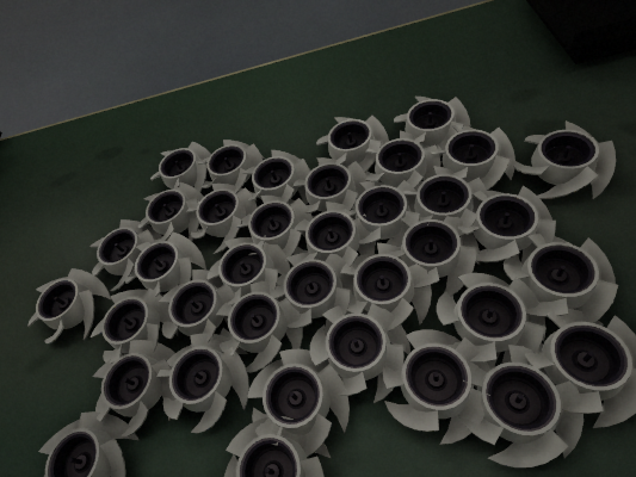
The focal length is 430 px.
- What's the depth to the white rotor at x=162, y=266 (cm)? Leave out the unit.
= 23.0
- The surface at x=353, y=163 is how far from the white spiky shapes at x=420, y=382 (cm)? Leave out the unit.
= 11.8
- Looking at this photo, what's the depth of the surface at x=436, y=425 (cm)? Leave out the unit.
= 15.8
- For this photo, is the white spiky shapes at x=420, y=382 or the surface at x=211, y=82 closer to the camera?
= white spiky shapes at x=420, y=382
- I want to know how far the surface at x=554, y=67 is from the camera. Report lengths in cm. Leave out the unit.
= 26.4
- What is the Euclidean distance between the white rotor at x=162, y=266 and the surface at x=628, y=30 (cm)? Leave out the unit.
= 28.3
